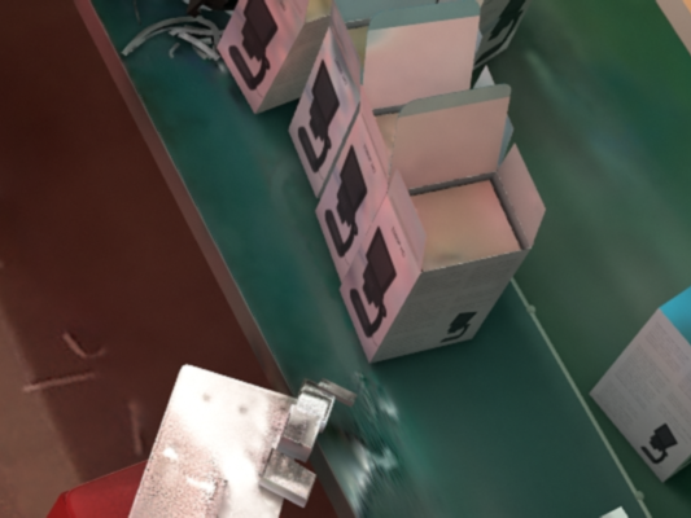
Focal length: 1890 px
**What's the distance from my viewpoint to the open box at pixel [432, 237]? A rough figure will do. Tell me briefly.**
Maybe 219 centimeters.

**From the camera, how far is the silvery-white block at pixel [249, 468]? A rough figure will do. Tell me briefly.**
Roughly 221 centimeters from the viewpoint.

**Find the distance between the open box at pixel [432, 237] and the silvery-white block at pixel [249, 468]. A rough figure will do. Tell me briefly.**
Just about 35 centimeters.

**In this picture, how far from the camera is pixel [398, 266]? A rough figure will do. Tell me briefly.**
221 centimeters from the camera.

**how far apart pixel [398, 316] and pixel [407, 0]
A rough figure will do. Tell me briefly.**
roughly 40 centimeters

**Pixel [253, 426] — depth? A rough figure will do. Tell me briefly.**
Approximately 224 centimeters.

